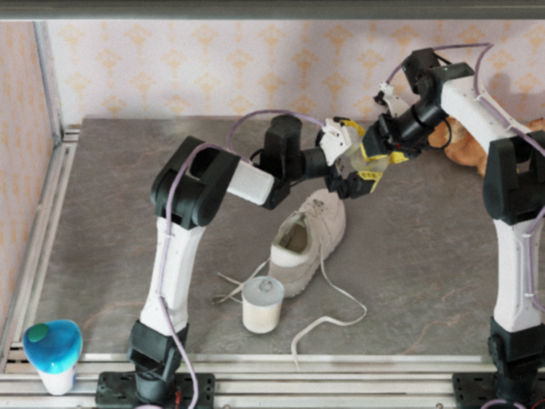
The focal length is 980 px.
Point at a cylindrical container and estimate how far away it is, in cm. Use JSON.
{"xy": [267, 306], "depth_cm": 172.1}
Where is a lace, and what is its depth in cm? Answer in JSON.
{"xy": [233, 292], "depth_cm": 185.0}
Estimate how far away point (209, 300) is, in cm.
184.0
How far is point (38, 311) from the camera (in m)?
1.815
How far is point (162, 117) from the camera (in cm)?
228.2
